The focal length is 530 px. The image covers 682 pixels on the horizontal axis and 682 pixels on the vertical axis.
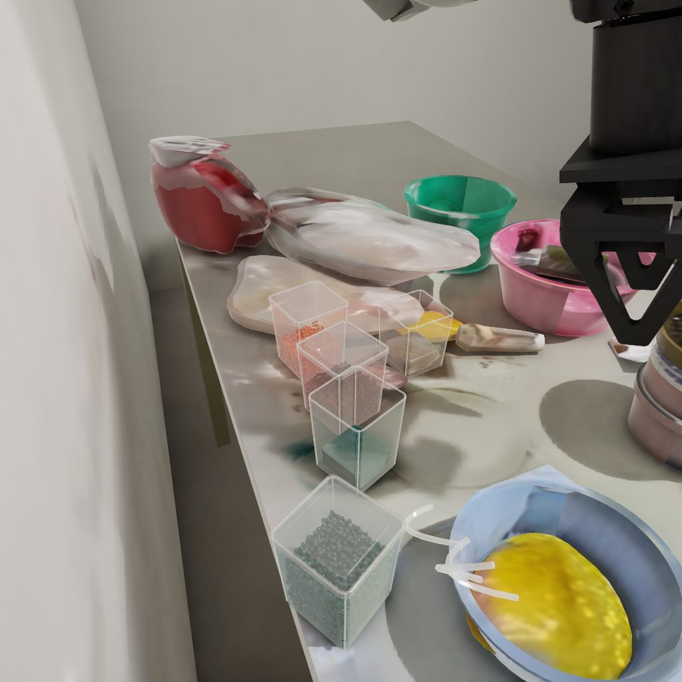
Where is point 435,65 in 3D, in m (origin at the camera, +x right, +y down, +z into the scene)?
(0.357, -1.045, 2.004)

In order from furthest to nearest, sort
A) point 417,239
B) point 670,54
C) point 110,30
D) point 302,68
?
1. point 302,68
2. point 110,30
3. point 417,239
4. point 670,54

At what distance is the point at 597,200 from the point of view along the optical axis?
9.99 inches

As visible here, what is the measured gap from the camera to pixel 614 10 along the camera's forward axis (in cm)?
22.6

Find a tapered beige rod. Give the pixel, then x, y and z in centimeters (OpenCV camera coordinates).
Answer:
(493, 336), at (13.8, -0.5, 48.0)

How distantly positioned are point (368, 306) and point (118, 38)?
1.507m

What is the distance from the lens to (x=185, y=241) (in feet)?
2.187

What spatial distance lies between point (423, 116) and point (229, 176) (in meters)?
1.741

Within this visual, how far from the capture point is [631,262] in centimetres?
33.2

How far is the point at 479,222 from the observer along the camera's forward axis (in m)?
0.568

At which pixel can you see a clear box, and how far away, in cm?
[361, 435], 32.3 cm

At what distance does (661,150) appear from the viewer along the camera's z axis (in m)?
0.241

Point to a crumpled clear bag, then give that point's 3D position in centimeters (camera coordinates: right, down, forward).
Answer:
(351, 224), at (1.2, -12.7, 57.2)

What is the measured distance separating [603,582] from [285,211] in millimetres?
484

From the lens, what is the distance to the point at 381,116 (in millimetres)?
2025

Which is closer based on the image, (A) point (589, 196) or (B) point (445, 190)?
(A) point (589, 196)

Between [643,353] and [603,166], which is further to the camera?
[643,353]

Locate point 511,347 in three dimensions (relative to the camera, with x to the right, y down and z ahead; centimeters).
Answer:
(15.5, 0.6, 48.3)

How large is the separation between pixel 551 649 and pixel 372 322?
0.296 metres

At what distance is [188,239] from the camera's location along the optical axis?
0.657m
